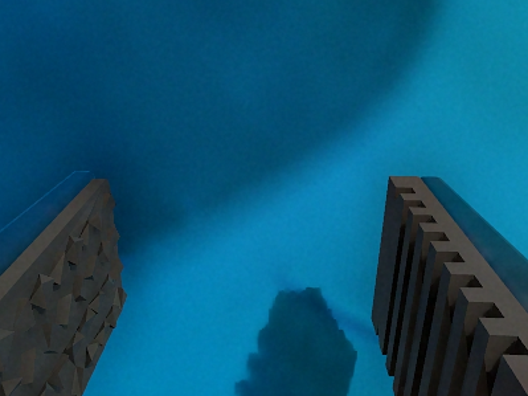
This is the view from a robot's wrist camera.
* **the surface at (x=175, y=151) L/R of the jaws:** left
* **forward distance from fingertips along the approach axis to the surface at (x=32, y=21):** 3.5 centimeters
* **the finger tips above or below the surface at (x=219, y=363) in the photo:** above
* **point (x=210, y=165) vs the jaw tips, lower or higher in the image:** higher
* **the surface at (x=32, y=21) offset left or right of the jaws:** left by 4.6 centimeters
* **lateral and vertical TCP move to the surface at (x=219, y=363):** left by 0.6 centimeters; down by 3.0 centimeters
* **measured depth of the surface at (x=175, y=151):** 9.2 centimeters
